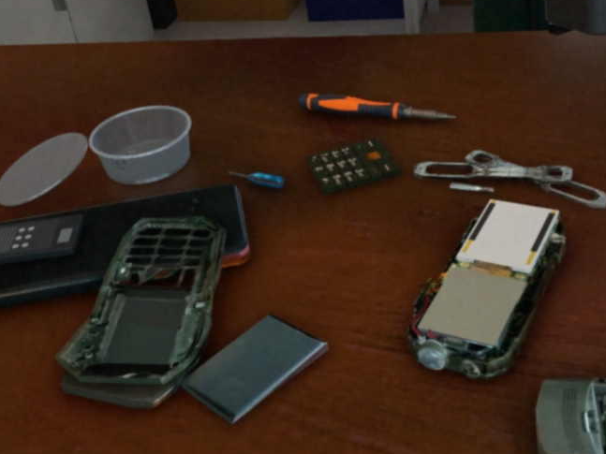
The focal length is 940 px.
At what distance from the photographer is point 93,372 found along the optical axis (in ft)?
1.585

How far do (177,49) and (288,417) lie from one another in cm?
46.3

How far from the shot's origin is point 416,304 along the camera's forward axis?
1.575ft

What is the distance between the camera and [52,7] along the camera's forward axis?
2040mm

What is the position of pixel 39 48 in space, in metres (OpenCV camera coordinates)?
(-0.245, -0.167, 0.874)

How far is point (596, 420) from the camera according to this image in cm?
40.3

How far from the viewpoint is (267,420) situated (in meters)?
0.452

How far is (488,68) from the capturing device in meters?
0.717

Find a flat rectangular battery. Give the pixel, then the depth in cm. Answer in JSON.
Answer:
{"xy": [271, 338], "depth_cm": 49.2}

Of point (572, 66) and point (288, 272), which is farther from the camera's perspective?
point (572, 66)

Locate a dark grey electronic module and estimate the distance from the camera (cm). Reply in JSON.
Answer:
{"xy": [48, 231], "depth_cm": 57.6}

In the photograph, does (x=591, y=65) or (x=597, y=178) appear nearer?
(x=597, y=178)

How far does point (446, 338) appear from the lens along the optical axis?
0.454 meters

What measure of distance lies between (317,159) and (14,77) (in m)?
0.337

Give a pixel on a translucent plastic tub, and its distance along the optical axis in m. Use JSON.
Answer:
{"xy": [170, 146], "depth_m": 0.636}

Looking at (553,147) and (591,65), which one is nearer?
(553,147)

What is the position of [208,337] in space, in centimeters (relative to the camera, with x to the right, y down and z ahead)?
(-4.8, 5.6, 49.0)

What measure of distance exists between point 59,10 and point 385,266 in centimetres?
169.0

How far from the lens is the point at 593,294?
490 mm

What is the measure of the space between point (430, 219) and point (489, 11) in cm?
67.6
